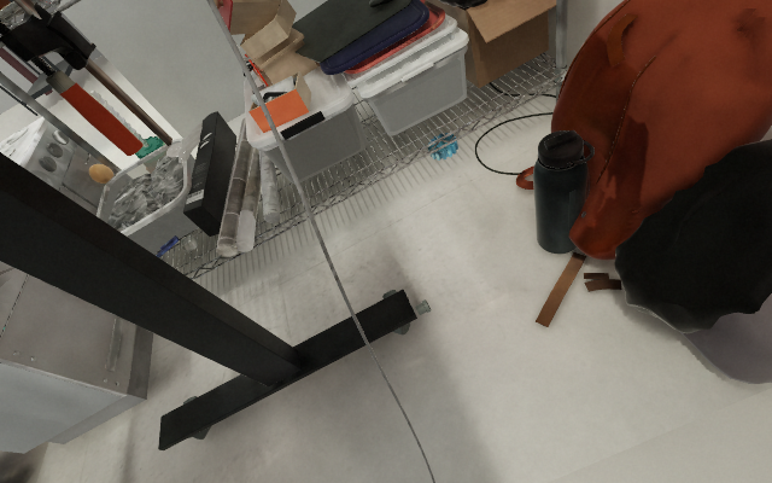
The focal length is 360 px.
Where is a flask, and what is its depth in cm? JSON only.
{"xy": [559, 153], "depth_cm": 59.8}
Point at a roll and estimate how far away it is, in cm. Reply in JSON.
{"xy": [241, 169], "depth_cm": 111.8}
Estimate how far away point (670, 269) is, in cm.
51.5
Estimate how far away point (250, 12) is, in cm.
90.6
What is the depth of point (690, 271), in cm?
49.5
